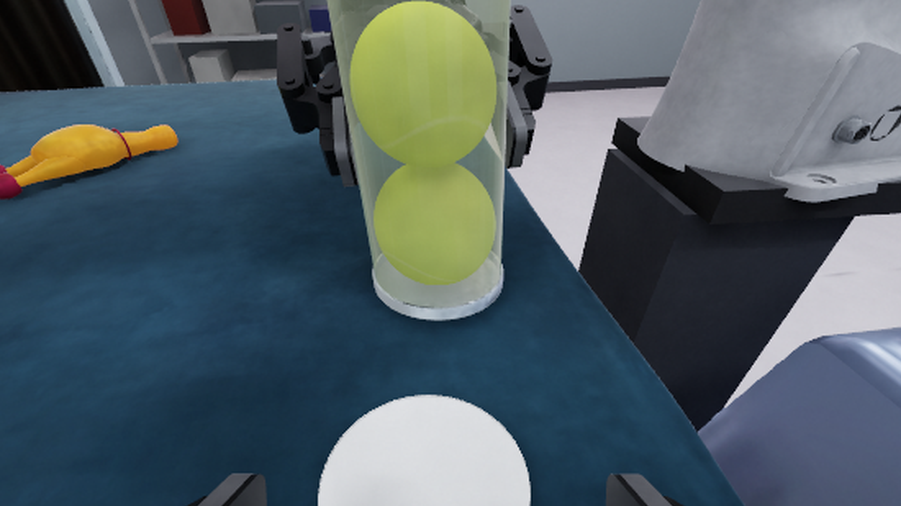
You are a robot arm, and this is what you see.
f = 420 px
The yellow rubber chicken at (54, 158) lies to the gripper's left.
The hand-frame displacement from the fingertips to the transparent canister at (431, 202) is 0.3 cm to the left, 8.9 cm up and 7.4 cm forward.
Compared with the fingertips, pixel (97, 238) sits off to the side by 23.0 cm to the left.
